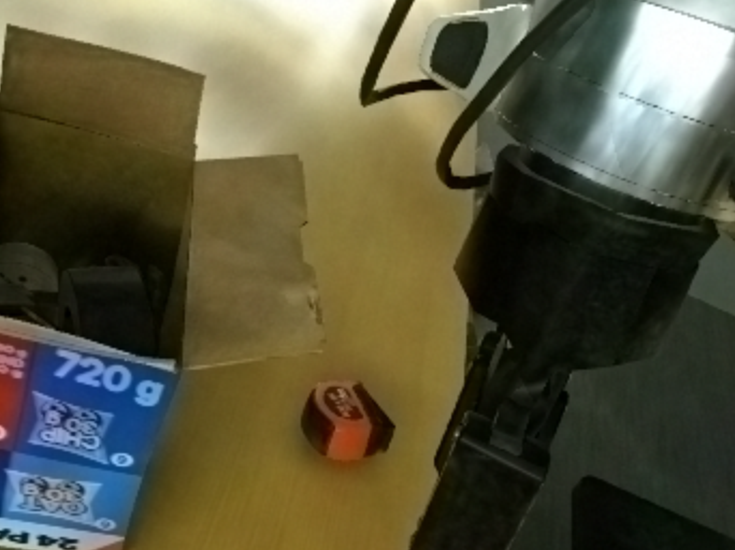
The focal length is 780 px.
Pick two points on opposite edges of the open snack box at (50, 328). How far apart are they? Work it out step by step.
Real span: about 38.4 cm
Edges: (21, 549), (89, 42)
Span in pixels = sqrt((89 - 21)^2 + (549 - 42)^2) = 512 px
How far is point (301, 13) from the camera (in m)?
1.707
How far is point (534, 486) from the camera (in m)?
0.220
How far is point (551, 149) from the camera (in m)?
0.221
